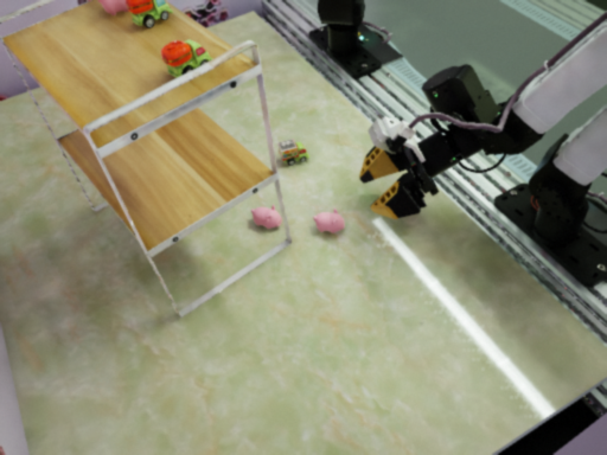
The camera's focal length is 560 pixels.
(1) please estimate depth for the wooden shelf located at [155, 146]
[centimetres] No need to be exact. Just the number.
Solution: 82
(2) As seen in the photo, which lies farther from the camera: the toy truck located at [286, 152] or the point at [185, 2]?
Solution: point at [185, 2]
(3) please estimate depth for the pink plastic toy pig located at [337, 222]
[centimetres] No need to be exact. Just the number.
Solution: 88
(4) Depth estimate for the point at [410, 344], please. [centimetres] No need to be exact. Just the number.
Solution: 76
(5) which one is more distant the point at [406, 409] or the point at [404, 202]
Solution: point at [404, 202]
